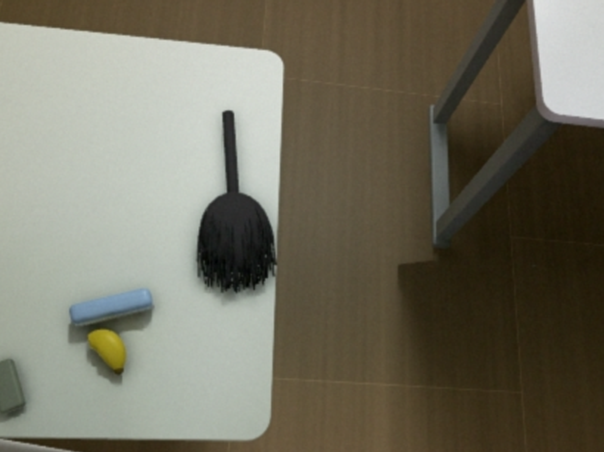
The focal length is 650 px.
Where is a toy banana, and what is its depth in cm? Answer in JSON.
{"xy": [111, 351], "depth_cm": 81.3}
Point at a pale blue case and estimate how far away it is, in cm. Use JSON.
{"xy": [111, 306], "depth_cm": 82.5}
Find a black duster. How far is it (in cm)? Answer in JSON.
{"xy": [226, 224], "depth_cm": 89.7}
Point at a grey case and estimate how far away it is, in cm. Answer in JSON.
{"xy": [8, 385], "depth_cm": 79.4}
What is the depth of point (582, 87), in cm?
112.1
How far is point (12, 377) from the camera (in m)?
0.798
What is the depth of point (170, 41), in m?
1.018
